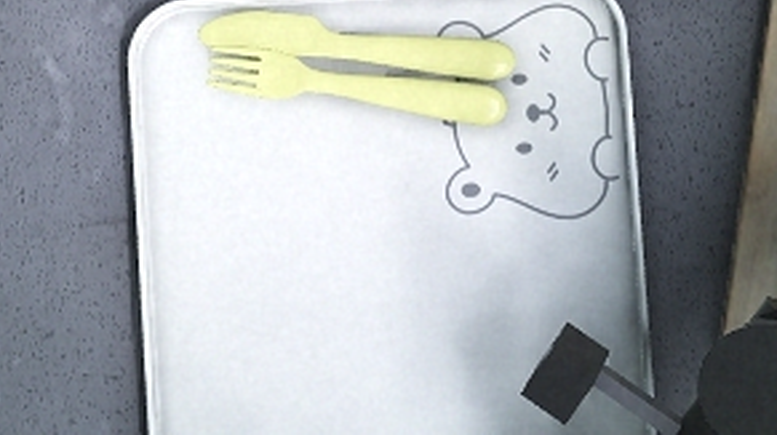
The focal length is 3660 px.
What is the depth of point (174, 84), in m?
1.90
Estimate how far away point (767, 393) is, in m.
1.63
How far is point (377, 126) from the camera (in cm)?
189.6
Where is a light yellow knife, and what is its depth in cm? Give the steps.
Position in the image: (444, 62)
Edge pixels: (203, 24), (515, 61)
Apparent span = √((515 - 203)² + (61 - 24)²) = 314 px
Actual span ≈ 16.3 cm
Depth = focal length · actual span / apparent span = 3660 · 16.3 / 314 = 190.0 cm
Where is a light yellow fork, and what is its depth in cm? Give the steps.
Position in the image: (471, 102)
Edge pixels: (259, 72), (506, 104)
Apparent span = √((506 - 259)² + (104 - 72)²) = 249 px
Actual span ≈ 12.9 cm
Depth = focal length · actual span / apparent span = 3660 · 12.9 / 249 = 189.6 cm
